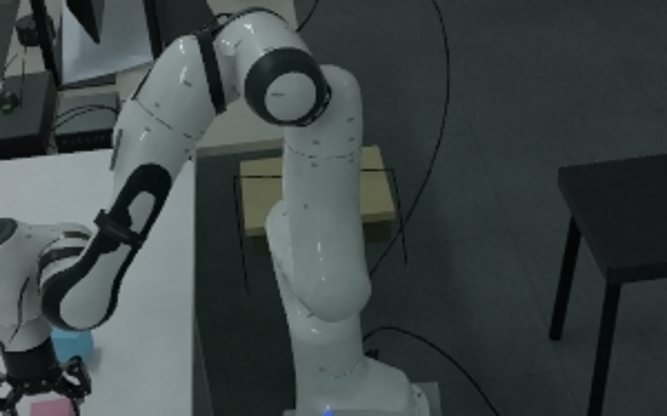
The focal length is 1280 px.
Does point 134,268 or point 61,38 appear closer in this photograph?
point 134,268

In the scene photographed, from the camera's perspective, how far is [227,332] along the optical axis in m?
3.362

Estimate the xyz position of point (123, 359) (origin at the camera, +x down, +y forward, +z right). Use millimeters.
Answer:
(250, 2094, -347)

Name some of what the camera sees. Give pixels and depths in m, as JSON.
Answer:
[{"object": "chair seat", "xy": [610, 203], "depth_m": 2.872}]

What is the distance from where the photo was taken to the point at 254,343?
3314mm

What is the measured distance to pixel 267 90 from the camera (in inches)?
64.08

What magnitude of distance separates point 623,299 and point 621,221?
1.969 ft

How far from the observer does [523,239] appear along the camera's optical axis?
11.879ft

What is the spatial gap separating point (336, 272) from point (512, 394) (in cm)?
139.9

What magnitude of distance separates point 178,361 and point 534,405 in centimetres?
122.7

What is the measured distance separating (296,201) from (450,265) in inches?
70.09

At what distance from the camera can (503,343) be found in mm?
3241

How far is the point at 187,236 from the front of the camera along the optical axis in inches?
93.88

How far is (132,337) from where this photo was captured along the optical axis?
2.142 m

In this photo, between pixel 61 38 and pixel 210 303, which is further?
pixel 210 303

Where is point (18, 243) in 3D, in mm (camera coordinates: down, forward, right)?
(48, 1709, -423)

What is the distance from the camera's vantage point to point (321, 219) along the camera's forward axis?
5.912 ft

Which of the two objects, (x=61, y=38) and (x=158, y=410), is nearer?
(x=158, y=410)
